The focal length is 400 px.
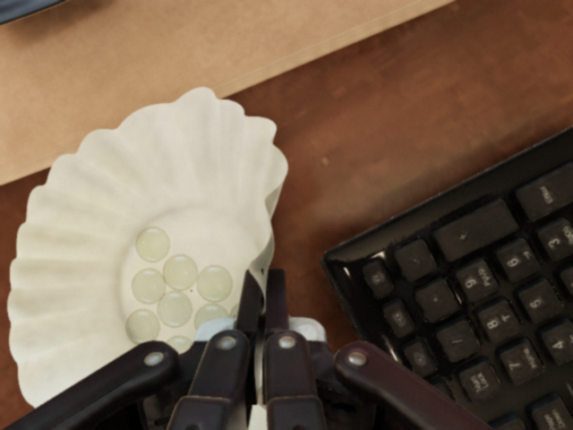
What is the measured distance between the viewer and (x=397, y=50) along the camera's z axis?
0.199 meters

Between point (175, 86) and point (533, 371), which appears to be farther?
point (175, 86)

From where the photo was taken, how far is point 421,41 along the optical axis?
197 millimetres

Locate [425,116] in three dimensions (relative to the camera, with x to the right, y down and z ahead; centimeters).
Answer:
(6.9, -4.9, 19.6)

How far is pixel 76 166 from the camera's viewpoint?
163 mm

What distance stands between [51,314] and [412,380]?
6.57 inches

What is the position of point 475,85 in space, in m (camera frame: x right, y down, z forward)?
(0.092, -0.063, 0.193)

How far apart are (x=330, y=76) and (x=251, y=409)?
15.9 centimetres

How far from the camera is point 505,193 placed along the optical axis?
0.173 meters

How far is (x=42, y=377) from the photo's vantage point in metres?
0.174

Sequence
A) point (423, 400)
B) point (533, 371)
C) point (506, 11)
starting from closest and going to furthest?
point (423, 400) < point (533, 371) < point (506, 11)

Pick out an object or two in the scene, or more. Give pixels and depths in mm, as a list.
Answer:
- glass drop (213,282): 188 mm

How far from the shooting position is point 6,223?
0.774 feet

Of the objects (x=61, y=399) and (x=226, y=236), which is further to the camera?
(x=226, y=236)

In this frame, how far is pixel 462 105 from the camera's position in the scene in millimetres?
194

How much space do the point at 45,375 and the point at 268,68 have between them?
0.177 meters

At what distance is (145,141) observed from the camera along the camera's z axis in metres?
0.168

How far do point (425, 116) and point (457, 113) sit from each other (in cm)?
1.5
